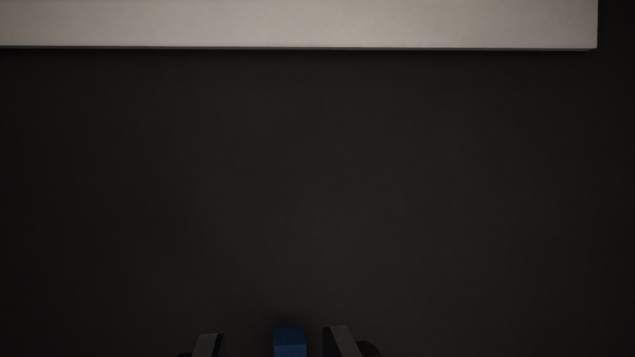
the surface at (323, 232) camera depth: 8.2 inches
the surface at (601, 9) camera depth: 8.5 inches
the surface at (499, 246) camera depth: 8.6 inches
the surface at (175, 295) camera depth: 8.0 inches
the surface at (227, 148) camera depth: 7.9 inches
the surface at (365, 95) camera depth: 8.1 inches
